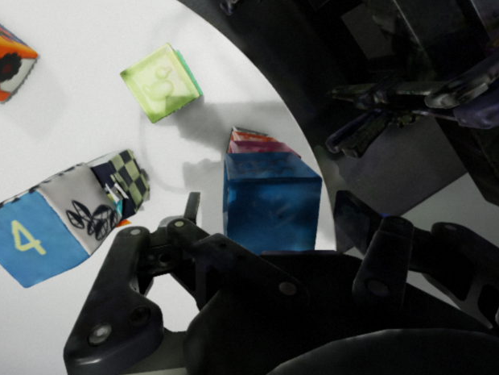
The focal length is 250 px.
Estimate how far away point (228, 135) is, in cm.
34.8
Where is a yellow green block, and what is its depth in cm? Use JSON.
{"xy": [154, 88], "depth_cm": 23.2}
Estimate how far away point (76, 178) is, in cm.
24.8
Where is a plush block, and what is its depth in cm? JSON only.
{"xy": [45, 234], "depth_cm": 21.2}
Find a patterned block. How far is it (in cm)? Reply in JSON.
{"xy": [124, 169], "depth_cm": 31.2}
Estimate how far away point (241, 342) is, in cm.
6.1
